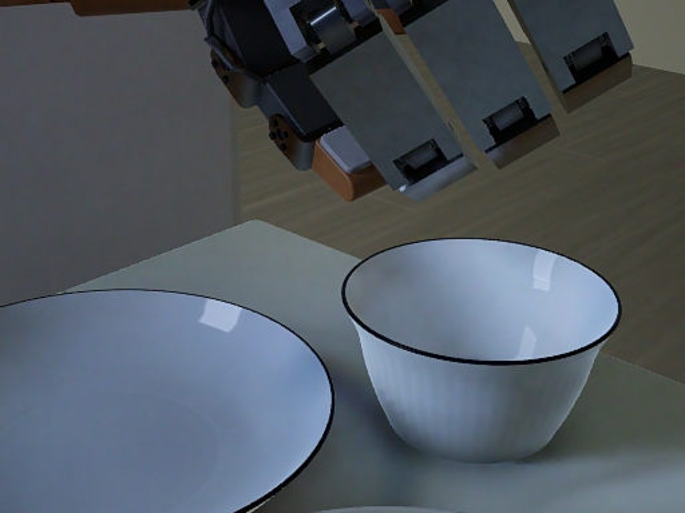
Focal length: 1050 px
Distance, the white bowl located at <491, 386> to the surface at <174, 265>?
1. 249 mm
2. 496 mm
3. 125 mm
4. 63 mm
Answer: 1. 249 mm
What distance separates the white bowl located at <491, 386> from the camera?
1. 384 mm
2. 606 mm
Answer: 1. 384 mm
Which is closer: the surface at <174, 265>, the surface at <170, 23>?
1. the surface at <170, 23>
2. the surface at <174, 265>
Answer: 2. the surface at <174, 265>
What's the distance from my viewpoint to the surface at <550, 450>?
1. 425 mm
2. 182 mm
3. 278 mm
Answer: 1. 425 mm
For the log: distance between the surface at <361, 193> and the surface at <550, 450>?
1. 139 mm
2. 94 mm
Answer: 1. 139 mm
